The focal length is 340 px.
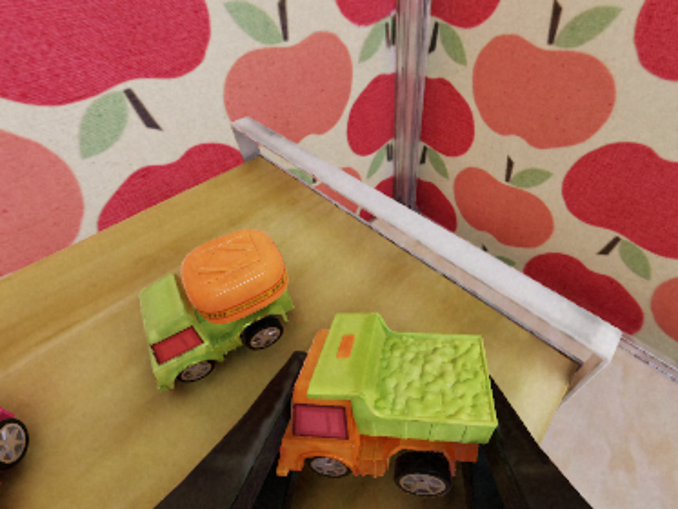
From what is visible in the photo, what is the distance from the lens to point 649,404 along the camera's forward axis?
378 millimetres

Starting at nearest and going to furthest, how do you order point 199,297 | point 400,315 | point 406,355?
point 406,355
point 199,297
point 400,315

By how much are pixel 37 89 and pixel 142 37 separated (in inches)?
3.56

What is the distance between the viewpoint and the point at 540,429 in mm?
100

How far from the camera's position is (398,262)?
14.9 cm

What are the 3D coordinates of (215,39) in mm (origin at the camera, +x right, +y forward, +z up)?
(-116, 348, 221)

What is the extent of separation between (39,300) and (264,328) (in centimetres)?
10.1

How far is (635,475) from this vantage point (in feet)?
1.12

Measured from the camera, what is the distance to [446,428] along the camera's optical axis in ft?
0.22

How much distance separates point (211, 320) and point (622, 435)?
491 mm

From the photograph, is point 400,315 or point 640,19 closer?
point 400,315

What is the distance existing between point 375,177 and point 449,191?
14.5 cm

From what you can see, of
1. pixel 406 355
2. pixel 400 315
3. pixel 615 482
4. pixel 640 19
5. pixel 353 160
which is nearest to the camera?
pixel 406 355

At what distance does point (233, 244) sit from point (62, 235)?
33.8 centimetres

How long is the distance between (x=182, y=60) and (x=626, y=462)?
63.5cm

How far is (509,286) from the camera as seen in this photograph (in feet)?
0.35

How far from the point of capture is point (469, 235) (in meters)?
0.63

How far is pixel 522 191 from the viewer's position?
0.48 m

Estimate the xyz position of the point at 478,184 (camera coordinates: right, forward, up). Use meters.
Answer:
(0.253, 0.542, 0.126)

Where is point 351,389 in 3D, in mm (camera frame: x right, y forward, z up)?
(4, 69, -26)

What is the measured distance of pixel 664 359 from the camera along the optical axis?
1.469ft

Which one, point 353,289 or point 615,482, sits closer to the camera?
point 353,289

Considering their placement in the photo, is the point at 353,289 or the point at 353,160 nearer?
the point at 353,289
